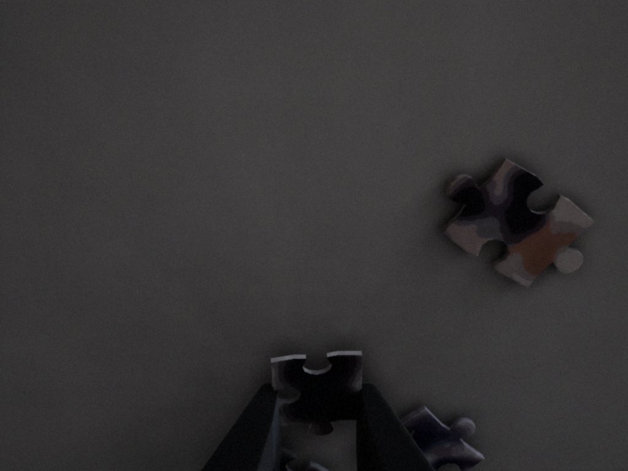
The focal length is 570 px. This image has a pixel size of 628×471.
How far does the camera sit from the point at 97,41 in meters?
0.083

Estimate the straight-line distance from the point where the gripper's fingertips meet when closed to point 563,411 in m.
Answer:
0.050

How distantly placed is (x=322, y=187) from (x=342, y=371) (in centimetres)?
3.2

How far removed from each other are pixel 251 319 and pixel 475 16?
63 millimetres

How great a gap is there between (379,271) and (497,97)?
3.5 centimetres

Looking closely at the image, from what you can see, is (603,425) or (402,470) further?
(603,425)

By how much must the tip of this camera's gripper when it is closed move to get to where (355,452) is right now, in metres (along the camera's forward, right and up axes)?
(0.012, 0.008, -0.013)

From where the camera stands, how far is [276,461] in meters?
0.101

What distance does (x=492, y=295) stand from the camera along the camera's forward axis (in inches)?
4.04

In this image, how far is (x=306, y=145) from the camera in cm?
9.0

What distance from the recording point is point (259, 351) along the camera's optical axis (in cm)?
10.9

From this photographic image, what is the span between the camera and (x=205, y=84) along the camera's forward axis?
8.5 cm

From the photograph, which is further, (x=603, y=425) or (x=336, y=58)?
(x=603, y=425)

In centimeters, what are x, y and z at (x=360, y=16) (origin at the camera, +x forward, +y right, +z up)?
(8.1, 0.7, 3.1)

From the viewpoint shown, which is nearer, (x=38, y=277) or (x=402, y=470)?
(x=402, y=470)

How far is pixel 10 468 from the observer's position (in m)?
0.125

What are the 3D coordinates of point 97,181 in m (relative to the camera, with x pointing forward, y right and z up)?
(0.093, -0.035, 0.009)

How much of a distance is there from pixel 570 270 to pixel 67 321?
0.091 m

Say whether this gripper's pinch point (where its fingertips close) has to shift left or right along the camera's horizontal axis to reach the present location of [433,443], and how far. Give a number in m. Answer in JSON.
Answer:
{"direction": "right", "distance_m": 0.024}

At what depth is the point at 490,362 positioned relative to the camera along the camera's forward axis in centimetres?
11.0

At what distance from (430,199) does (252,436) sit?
4.7 cm

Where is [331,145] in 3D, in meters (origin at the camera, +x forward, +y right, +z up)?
(0.090, 0.003, 0.014)

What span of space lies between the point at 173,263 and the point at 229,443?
0.033m

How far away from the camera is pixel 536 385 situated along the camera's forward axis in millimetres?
113
